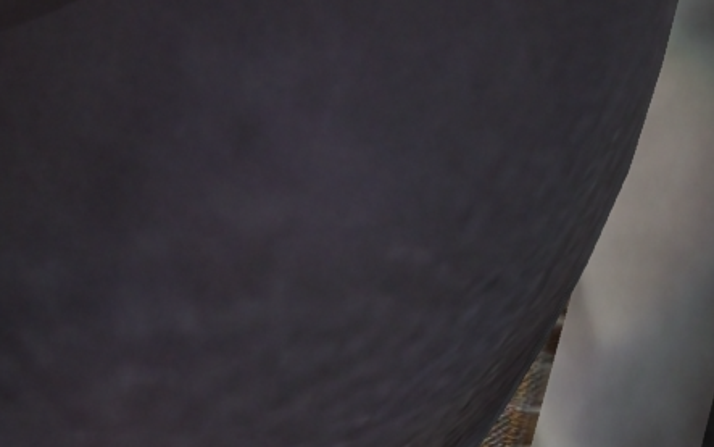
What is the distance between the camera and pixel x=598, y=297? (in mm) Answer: ~521 millimeters
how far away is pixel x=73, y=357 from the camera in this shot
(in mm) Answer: ~26 millimeters
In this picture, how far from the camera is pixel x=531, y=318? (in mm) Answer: ~66 millimeters
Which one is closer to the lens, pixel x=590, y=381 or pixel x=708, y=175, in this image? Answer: Pixel x=708, y=175
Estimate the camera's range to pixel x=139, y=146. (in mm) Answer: ~21 millimeters
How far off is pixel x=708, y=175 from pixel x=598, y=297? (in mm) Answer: ~173 millimeters
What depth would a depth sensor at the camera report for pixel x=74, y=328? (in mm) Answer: ~25 millimeters
